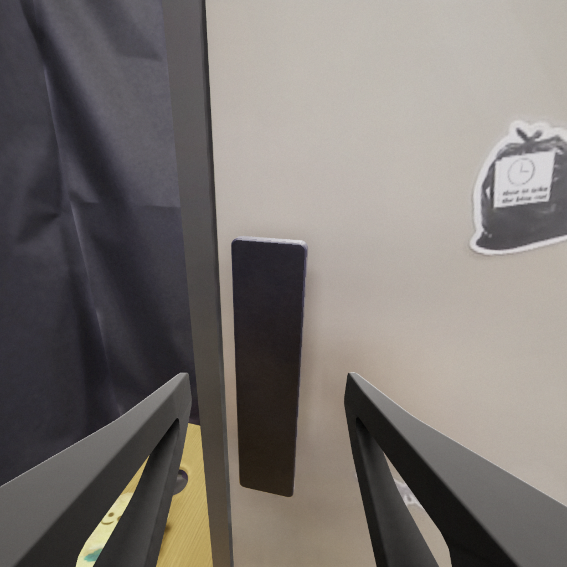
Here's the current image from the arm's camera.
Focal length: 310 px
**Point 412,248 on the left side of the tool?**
No

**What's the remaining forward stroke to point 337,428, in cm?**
4.7 cm

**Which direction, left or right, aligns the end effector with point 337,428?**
Right

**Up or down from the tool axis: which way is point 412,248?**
Up

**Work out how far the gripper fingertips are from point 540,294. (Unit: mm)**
126 mm

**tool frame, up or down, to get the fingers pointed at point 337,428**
Down

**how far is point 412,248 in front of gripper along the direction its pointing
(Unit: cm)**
4.8 cm

